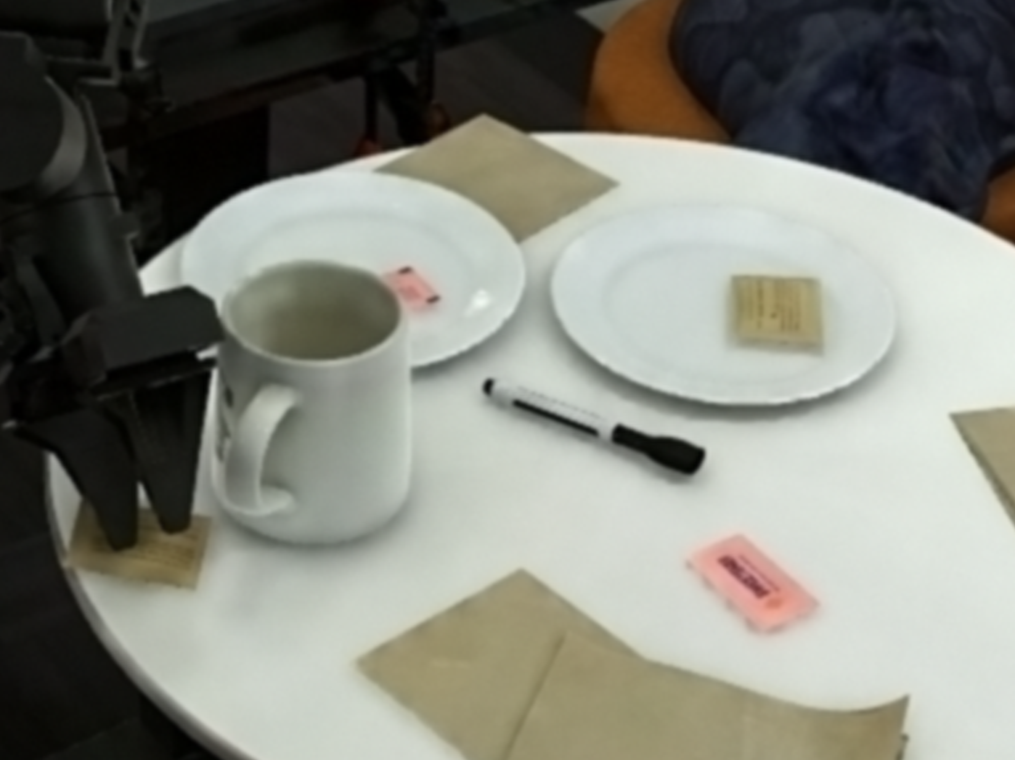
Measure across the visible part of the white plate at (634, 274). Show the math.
Real size ~ 18.6 cm
Edge pixels: (551, 283), (892, 325)
Size in pixels = sqrt((892 - 551)**2 + (325 - 283)**2) = 344 px
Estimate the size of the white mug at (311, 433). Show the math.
Real size ~ 13.6 cm
Edge pixels: (311, 260), (311, 542)
Size in pixels = 542 - 260 = 282 px
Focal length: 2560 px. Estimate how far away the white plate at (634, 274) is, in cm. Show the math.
Depth = focal length * real size / size in pixels = 2560 * 18.6 / 344 = 138.4 cm
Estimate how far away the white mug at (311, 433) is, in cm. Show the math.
Depth = focal length * real size / size in pixels = 2560 * 13.6 / 282 = 123.5 cm
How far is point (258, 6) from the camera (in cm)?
158.3
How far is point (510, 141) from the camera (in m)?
1.528
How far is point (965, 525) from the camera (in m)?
1.272
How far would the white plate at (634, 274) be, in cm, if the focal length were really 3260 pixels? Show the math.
Depth = focal length * real size / size in pixels = 3260 * 18.6 / 344 = 176.3 cm
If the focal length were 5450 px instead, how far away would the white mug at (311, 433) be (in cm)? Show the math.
Depth = focal length * real size / size in pixels = 5450 * 13.6 / 282 = 262.8 cm
